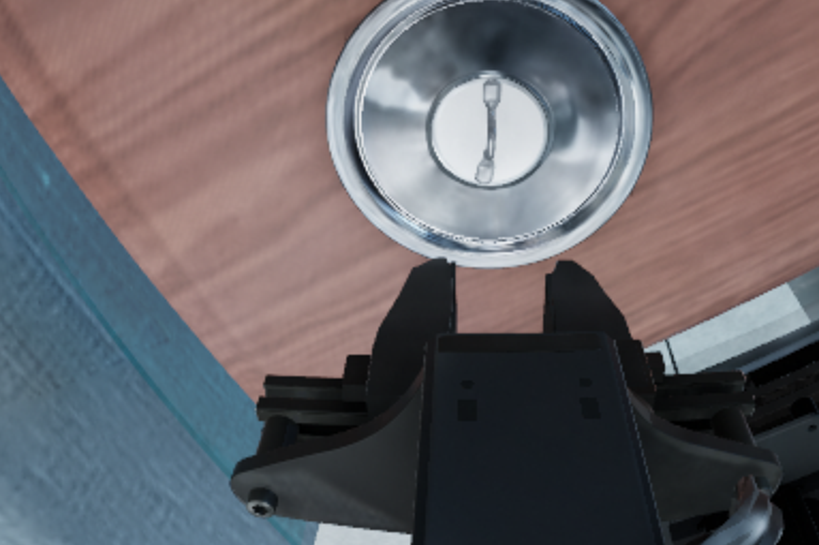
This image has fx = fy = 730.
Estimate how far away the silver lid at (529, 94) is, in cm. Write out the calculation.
Actual size ≈ 10.0 cm
Edges: (344, 187), (634, 42)
Apparent size = √((634 - 344)² + (187 - 42)²) = 324 px
Depth = focal length × actual size / apparent size = 730 × 10.0 / 324 = 22.5 cm
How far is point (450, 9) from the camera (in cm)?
20.5
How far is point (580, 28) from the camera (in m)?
0.208
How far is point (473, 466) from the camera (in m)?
0.084
